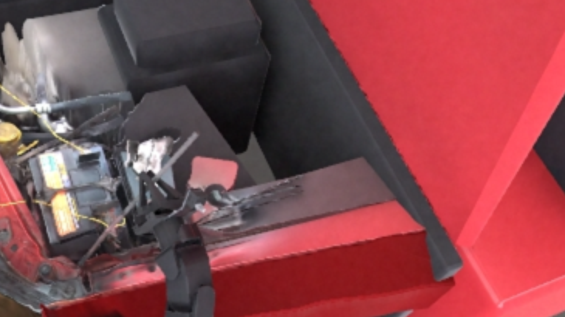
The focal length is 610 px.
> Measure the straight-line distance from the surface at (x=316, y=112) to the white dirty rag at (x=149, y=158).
Approximately 0.55 m.
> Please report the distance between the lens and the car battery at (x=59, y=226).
Close to 1.35 m.
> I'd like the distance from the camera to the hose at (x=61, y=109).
Its depth is about 1.55 m.
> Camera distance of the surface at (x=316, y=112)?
Approximately 1.77 m.
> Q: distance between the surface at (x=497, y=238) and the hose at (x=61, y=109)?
Best guess: 1.11 m.
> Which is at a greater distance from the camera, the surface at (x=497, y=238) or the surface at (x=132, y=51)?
The surface at (x=132, y=51) is further.
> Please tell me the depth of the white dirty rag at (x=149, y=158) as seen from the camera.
1.43 m.
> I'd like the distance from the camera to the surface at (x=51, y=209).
1.37 m, roughly.
